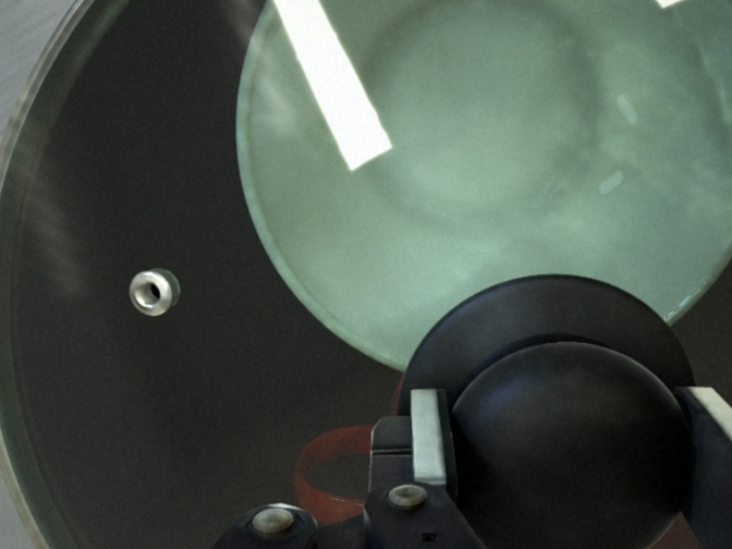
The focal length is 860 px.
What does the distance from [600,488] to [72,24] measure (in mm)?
132

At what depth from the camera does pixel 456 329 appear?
16.5 centimetres

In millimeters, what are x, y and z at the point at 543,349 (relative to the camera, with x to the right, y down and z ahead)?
(31, 13, 149)

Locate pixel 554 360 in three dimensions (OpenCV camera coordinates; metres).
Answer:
(0.032, 0.015, 0.146)

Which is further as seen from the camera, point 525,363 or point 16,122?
point 16,122

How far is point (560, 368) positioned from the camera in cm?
14.5

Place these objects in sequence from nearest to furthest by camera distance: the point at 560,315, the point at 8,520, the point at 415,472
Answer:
1. the point at 415,472
2. the point at 560,315
3. the point at 8,520

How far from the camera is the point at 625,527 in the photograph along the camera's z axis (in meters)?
0.147

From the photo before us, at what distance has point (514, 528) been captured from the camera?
0.148 meters

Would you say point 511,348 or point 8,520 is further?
point 8,520

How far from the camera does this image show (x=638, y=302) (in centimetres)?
16.4

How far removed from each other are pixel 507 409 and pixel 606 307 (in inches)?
1.29

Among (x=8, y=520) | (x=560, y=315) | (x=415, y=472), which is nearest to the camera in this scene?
(x=415, y=472)

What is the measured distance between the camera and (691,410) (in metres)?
0.151

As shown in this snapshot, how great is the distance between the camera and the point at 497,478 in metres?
0.146

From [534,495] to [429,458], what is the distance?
0.075ft

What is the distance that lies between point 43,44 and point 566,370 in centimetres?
21.6

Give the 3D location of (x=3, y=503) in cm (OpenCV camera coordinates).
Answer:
(-13.9, 8.8, 33.3)

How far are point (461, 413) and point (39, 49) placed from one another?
206 mm

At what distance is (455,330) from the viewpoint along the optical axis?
0.165m

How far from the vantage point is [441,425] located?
14.5cm

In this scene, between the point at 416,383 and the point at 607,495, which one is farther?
the point at 416,383

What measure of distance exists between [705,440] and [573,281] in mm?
37
